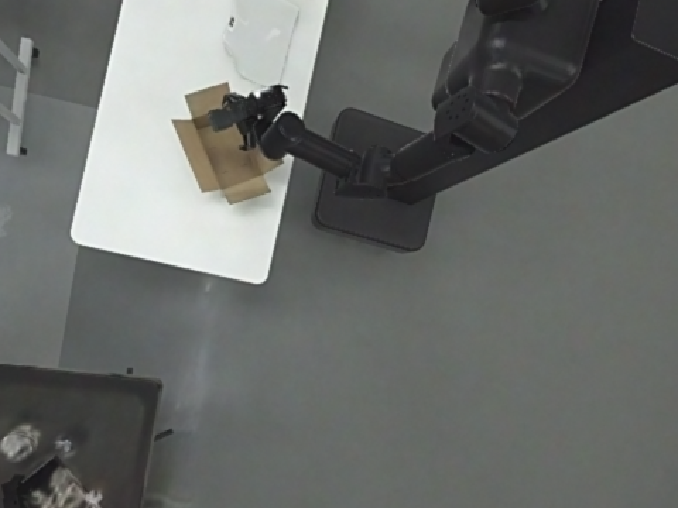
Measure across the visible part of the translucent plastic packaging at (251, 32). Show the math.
Actual span ≈ 19.6 cm
Edge pixels: (227, 26), (289, 43)
Apparent span = √((289 − 227)² + (43 − 26)²) = 64 px
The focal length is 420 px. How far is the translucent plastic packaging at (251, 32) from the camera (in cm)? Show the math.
Distance from the camera = focal length × actual span / apparent span = 420 × 19.6 / 64 = 128.6 cm
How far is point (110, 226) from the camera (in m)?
1.260
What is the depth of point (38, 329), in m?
1.924
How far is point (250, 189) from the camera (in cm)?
122.9
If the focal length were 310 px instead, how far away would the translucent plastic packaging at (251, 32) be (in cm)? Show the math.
Distance from the camera = focal length × actual span / apparent span = 310 × 19.6 / 64 = 94.9 cm
